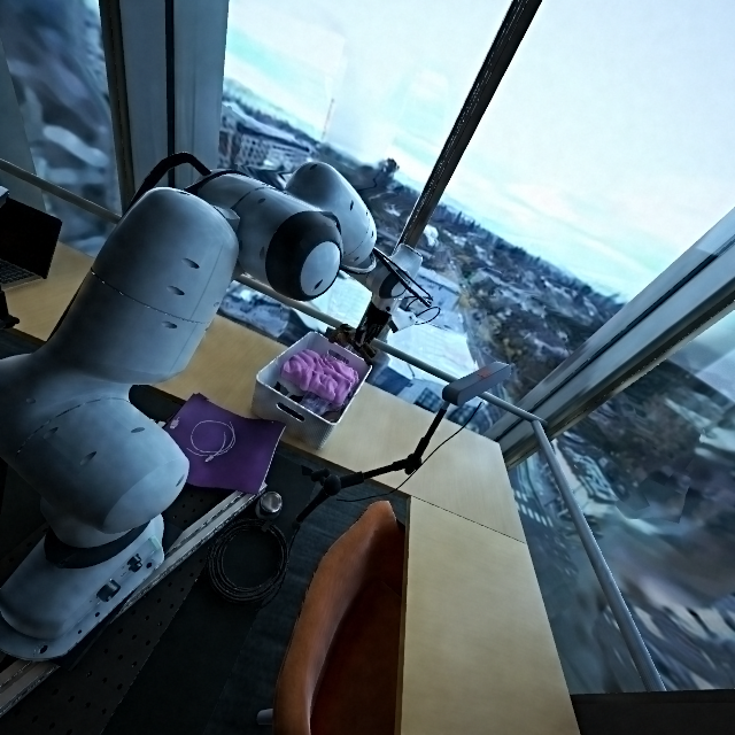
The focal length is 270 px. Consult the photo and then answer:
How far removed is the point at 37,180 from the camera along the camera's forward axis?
3.523 feet

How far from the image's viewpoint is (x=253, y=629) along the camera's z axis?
107.7 centimetres

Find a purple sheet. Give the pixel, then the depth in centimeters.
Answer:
[241,458], 72.6 centimeters

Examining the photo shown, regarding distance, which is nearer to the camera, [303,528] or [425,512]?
[425,512]

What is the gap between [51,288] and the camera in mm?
944

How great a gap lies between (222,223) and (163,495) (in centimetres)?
29.4

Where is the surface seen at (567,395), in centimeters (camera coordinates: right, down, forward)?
(94.3, 13.2, 129.2)

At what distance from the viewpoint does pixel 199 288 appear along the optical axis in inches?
10.78

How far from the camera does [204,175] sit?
0.33 m

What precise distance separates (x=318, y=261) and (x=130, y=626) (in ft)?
2.27

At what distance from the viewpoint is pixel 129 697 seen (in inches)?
17.11

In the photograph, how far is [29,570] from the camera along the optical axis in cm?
39.0

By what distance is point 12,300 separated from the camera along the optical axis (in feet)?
2.81

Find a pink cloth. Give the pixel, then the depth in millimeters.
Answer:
(315, 366), 995 millimeters

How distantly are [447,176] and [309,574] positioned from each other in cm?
168.5

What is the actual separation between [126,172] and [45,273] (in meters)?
0.45

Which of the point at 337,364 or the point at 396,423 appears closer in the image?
the point at 337,364

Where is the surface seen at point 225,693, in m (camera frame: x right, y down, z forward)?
(-0.486, 1.117, 0.942)

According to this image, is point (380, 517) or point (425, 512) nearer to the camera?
point (380, 517)
